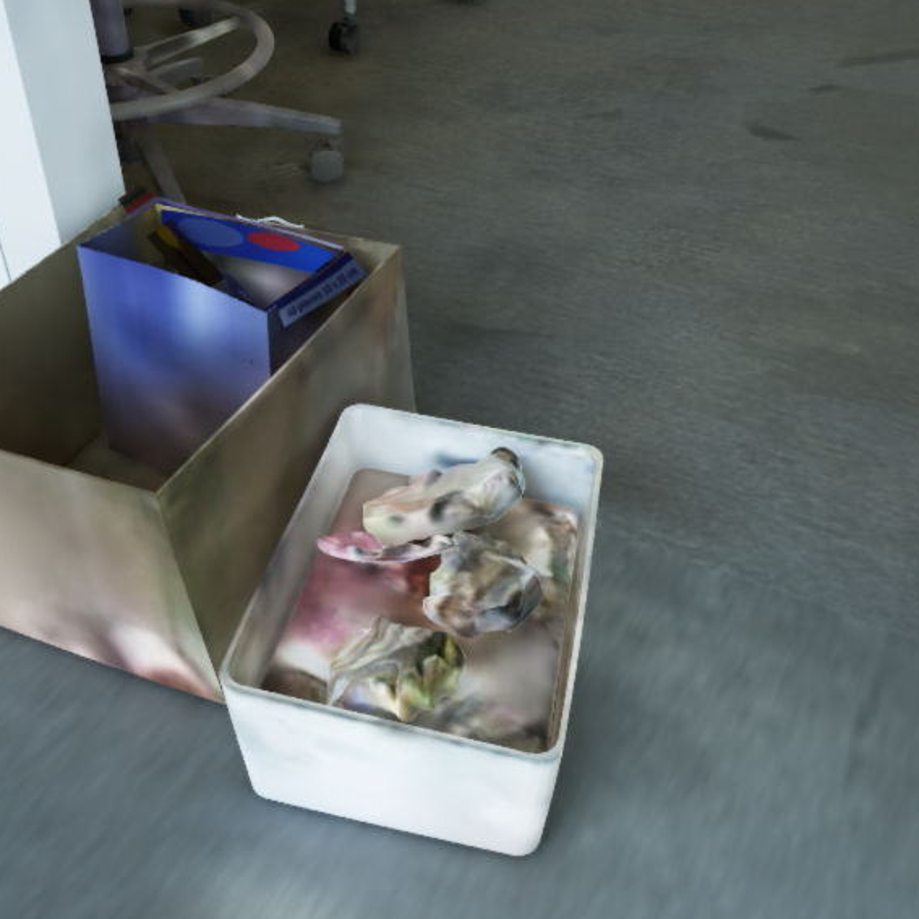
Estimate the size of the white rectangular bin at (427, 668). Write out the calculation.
Real size ≈ 40.7 cm
Edge pixels: (368, 823), (449, 419)
Size in pixels = sqrt((449 - 368)^2 + (823 - 419)^2) = 412 px
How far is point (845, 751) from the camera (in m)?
0.986
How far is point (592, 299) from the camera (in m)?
1.564
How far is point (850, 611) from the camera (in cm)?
110.9
